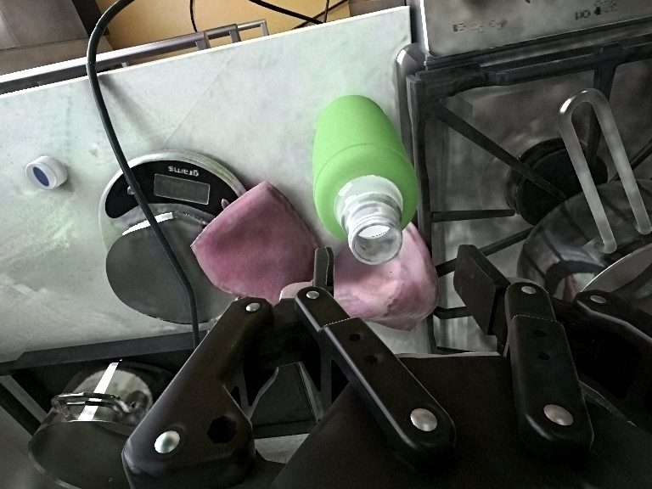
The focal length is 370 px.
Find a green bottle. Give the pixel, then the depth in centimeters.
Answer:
(365, 149), 21.2 centimeters

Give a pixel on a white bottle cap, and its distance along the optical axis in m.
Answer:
(52, 169), 0.362 m

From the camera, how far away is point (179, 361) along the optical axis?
1.665 ft

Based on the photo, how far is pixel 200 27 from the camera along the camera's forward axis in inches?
42.89

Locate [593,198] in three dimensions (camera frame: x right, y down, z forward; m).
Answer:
(0.166, -0.029, 0.231)

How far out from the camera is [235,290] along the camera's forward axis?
1.204 ft

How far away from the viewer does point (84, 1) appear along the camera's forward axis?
103.0 centimetres

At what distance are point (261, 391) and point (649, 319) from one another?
113 mm

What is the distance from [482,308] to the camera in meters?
0.14

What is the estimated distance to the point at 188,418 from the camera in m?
0.08

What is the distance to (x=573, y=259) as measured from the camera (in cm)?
29.5

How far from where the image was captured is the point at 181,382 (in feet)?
0.28

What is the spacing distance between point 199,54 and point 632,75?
16.01 inches

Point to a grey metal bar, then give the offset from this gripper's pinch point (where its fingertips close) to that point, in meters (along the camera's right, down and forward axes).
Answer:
(189,42), offset (-0.170, -0.215, 0.213)

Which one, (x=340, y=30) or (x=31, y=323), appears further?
(x=31, y=323)

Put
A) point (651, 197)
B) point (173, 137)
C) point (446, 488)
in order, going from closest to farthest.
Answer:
point (446, 488) → point (651, 197) → point (173, 137)

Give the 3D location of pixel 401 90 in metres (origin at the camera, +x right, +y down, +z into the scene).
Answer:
(0.067, -0.138, 0.334)

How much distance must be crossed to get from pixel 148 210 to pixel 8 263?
0.774 ft

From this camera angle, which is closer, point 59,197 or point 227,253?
point 227,253

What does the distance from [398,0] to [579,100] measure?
0.784 feet
